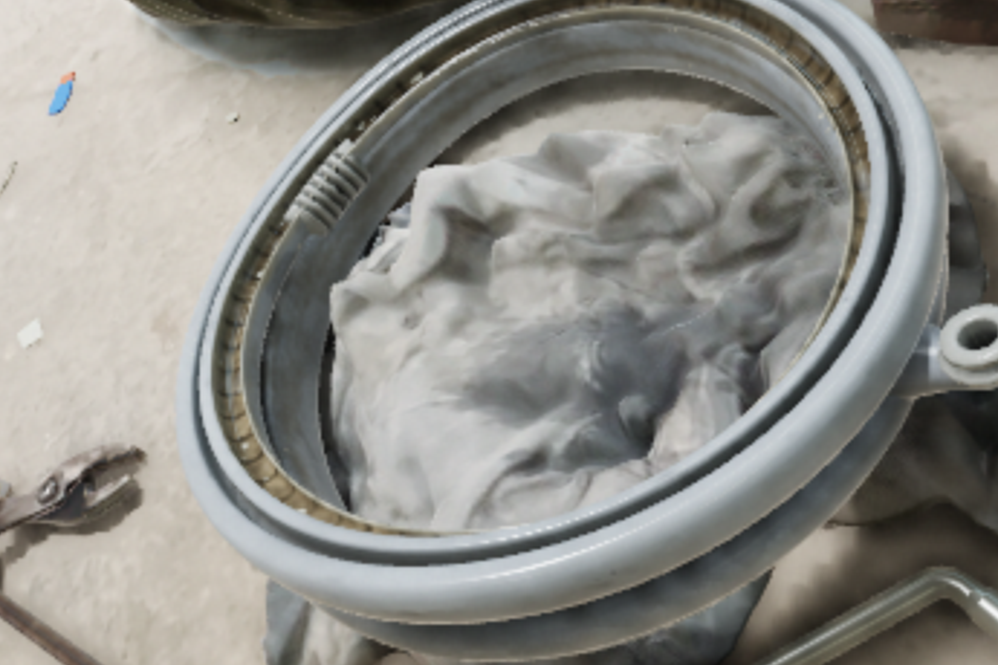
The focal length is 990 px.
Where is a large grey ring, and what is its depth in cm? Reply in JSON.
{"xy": [779, 56], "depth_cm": 42.0}
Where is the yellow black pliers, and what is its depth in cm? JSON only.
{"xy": [1, 513], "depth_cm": 53.8}
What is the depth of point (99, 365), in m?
0.596
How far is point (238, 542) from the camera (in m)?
0.356
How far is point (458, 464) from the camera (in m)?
0.419
